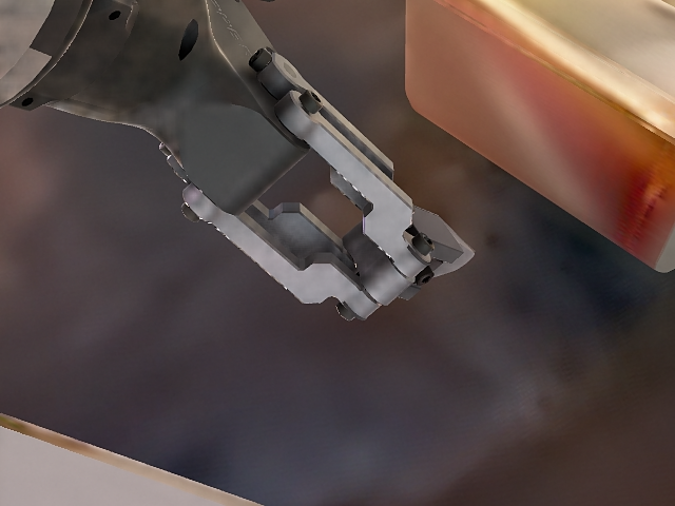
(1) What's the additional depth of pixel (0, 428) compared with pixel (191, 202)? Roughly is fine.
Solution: 14cm.
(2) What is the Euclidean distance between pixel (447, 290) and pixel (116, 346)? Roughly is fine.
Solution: 13cm.
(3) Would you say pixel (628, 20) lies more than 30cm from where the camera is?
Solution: Yes.
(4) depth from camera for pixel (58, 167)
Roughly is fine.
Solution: 67cm.
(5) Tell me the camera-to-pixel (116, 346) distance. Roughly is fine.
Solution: 64cm.
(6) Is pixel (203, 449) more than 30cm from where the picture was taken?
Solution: Yes.
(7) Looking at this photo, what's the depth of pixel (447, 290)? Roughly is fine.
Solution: 66cm.
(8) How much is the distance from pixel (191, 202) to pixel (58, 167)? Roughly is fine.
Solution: 27cm.
